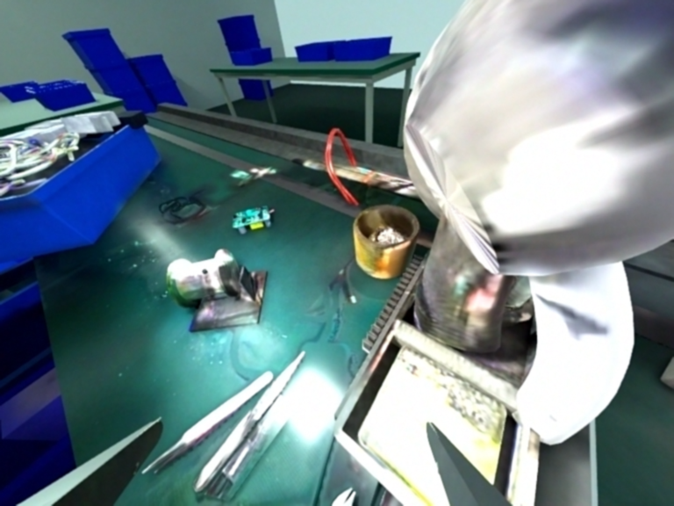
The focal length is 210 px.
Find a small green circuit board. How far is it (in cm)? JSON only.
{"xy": [254, 222], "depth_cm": 36.1}
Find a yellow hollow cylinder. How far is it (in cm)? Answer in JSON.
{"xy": [390, 241], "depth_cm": 27.3}
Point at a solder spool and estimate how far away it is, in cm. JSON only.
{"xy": [230, 290], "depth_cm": 25.1}
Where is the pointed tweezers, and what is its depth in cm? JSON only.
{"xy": [235, 438], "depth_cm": 18.4}
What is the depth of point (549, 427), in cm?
8.9
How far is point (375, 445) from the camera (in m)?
0.099
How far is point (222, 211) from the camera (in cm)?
43.2
